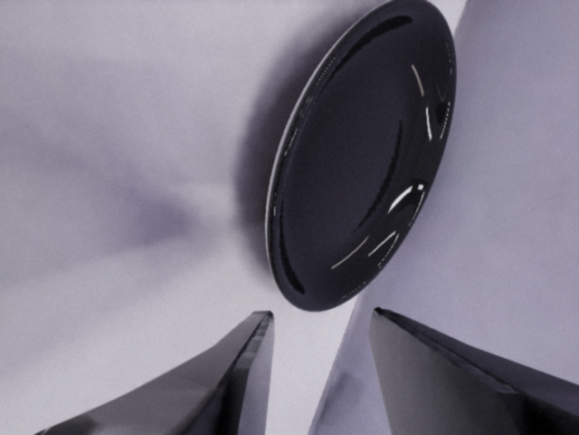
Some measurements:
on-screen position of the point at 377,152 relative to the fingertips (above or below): above
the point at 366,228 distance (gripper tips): 5.0 inches
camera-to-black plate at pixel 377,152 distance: 7.6 inches
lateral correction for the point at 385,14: 1.0 inches to the right
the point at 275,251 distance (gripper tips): 1.4 inches
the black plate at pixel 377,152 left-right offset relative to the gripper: 1.6 inches to the right
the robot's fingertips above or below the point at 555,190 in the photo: below
